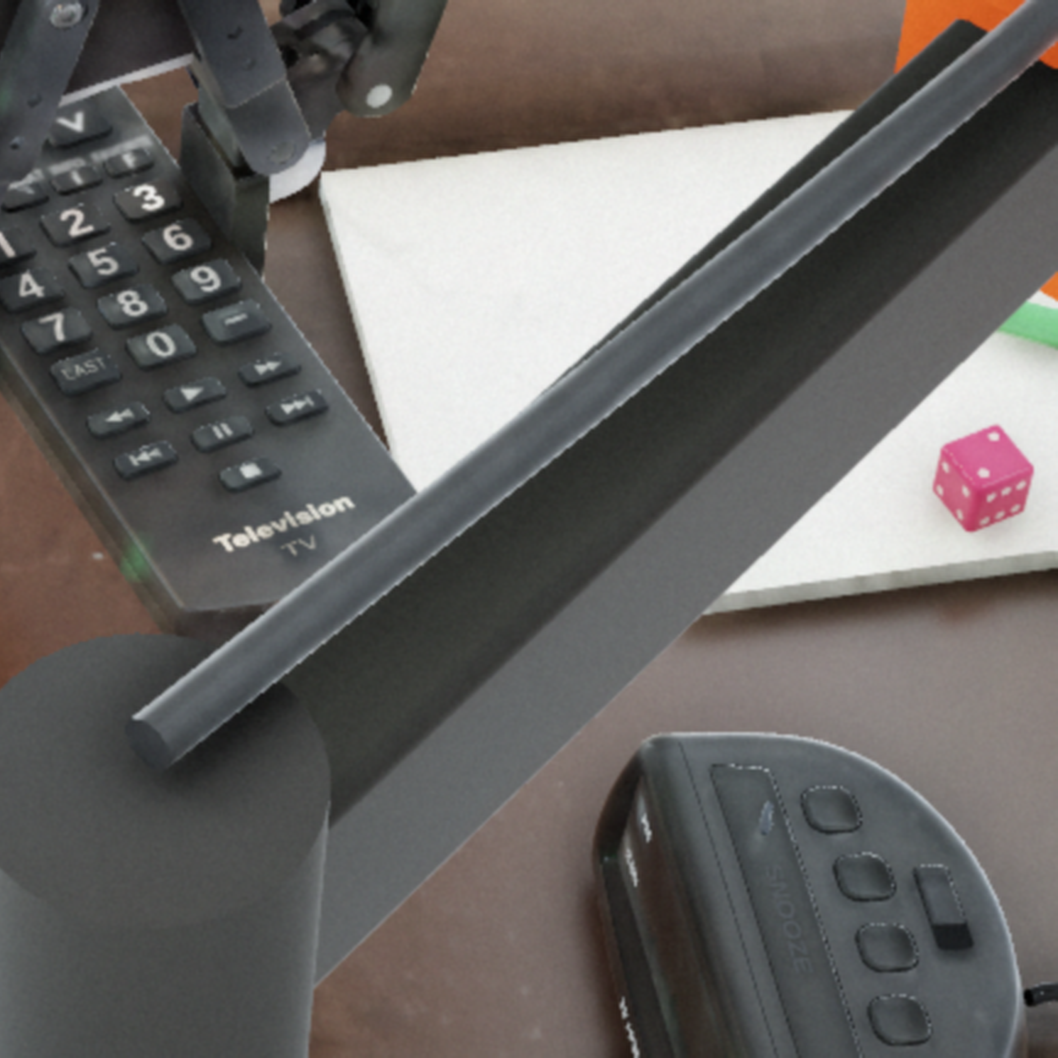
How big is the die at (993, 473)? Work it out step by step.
True span: about 2.0 cm
Opposite edges: (936, 496), (1028, 460)
Apparent span = sqrt((1028 - 936)^2 + (496 - 460)^2) = 99 px
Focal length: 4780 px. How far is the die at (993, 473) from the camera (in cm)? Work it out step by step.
Depth = focal length * true span / apparent span = 4780 * 2.0 / 99 = 96.6 cm
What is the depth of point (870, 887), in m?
0.838
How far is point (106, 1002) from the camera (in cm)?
33.6
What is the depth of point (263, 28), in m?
0.789
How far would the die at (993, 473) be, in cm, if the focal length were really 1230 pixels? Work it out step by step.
Depth = focal length * true span / apparent span = 1230 * 2.0 / 99 = 24.8 cm
